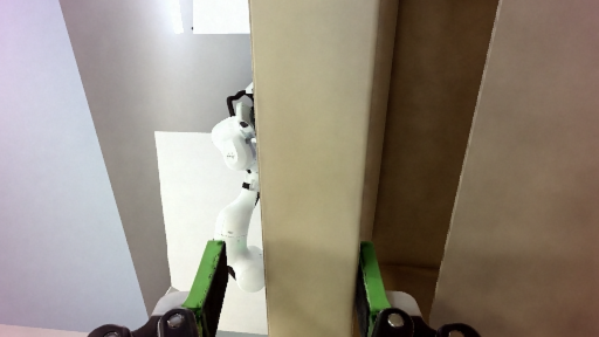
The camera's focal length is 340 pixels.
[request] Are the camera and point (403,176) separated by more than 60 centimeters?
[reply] nope
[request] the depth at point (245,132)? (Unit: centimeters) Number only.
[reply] 107.9
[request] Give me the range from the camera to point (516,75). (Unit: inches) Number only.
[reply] 4.1
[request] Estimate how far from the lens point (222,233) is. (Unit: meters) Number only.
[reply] 1.111
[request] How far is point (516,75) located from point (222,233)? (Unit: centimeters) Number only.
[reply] 108.1
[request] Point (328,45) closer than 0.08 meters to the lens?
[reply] nope
